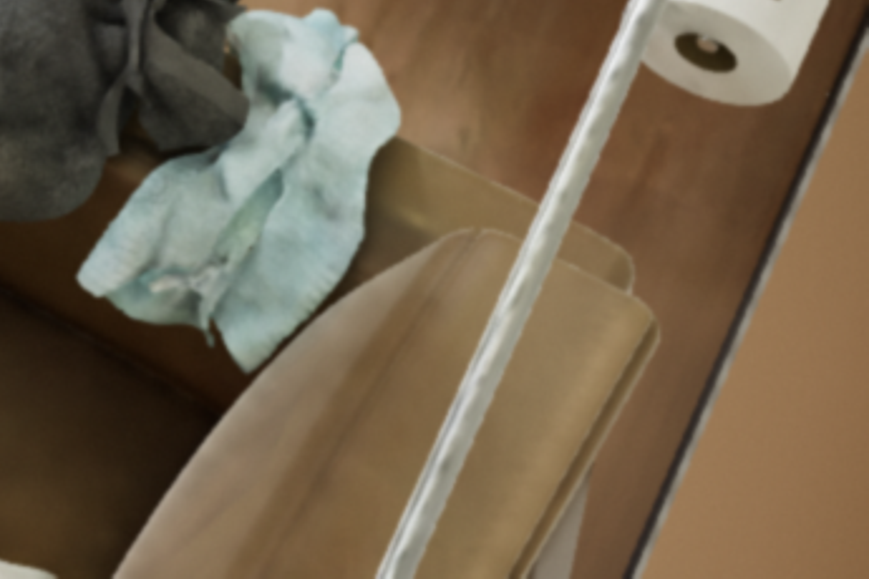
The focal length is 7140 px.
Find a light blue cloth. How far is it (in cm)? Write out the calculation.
Pixel: (308, 159)
Edge pixels: (180, 324), (357, 30)
Span in the image = √((357 - 180)² + (324 - 30)²) = 343 px
Real span ≈ 21.3 cm
Distance from the camera = focal length × real span / span in the image = 7140 × 21.3 / 343 = 443.4 cm
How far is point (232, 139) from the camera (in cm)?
436.4
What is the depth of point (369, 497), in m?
4.129
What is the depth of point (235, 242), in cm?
438.1
